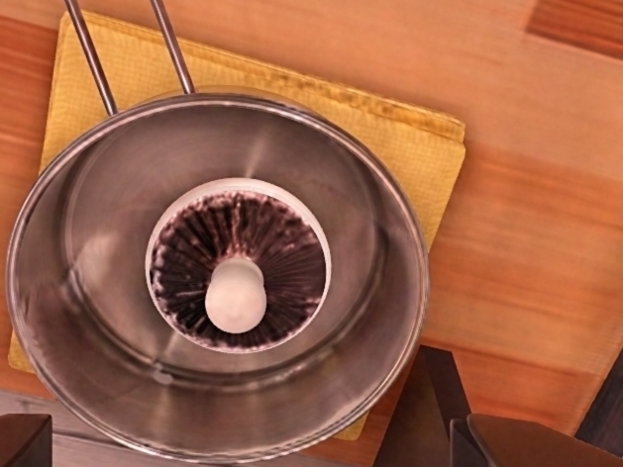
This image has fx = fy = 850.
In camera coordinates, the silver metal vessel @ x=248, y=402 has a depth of 238 millimeters.
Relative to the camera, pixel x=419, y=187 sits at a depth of 224 millimeters.
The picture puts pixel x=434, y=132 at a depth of 221 millimeters.
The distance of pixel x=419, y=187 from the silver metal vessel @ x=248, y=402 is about 77 millimeters.
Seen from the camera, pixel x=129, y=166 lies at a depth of 215 millimeters.
